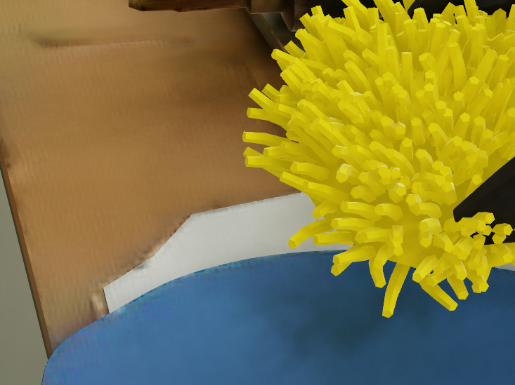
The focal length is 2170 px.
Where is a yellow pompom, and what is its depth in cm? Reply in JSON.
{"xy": [486, 88], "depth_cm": 55.3}
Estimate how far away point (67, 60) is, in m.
0.659
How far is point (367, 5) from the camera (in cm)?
64.1
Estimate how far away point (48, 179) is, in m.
0.630
